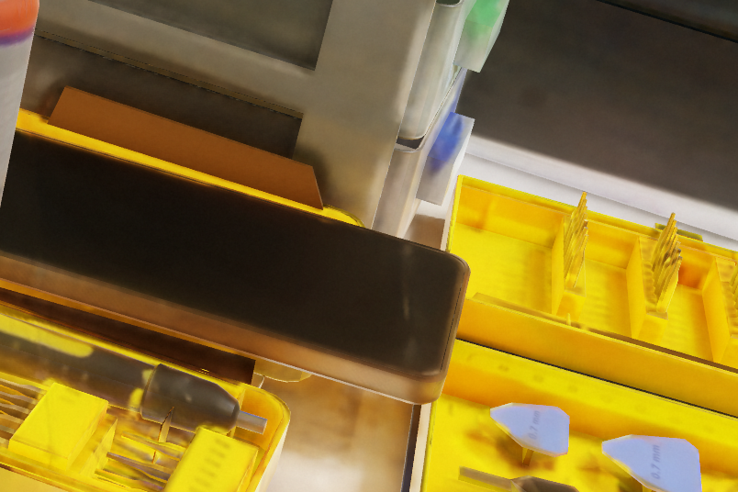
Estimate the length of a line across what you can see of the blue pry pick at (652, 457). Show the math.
Real size ≈ 3.0 cm
Opposite edges: (608, 440), (701, 477)
Size in pixels = √((701 - 608)² + (477 - 440)²) = 100 px
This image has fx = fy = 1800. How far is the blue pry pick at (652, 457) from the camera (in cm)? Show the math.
Distance from the camera = focal length · real size / size in pixels = 1800 · 3.0 / 100 = 54.0 cm
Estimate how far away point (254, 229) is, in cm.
58.6
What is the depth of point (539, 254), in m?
0.696
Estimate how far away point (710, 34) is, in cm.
73.5
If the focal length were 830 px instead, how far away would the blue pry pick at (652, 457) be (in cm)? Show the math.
Distance from the camera = focal length · real size / size in pixels = 830 · 3.0 / 100 = 24.9 cm
